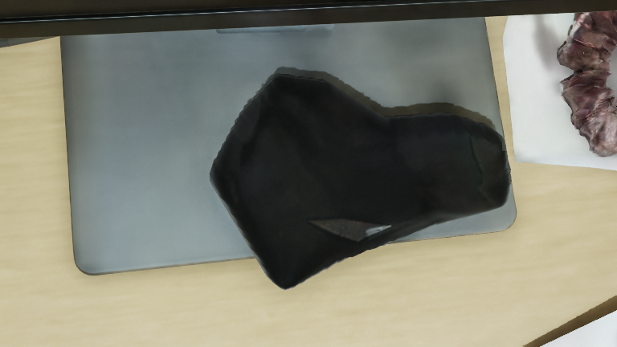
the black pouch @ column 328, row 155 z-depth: 72.7cm
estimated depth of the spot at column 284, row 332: 76.3cm
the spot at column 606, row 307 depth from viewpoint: 76.7cm
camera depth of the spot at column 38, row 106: 81.1cm
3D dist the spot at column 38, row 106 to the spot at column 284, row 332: 19.9cm
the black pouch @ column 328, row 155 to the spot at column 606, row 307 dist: 18.1cm
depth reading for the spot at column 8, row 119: 80.8cm
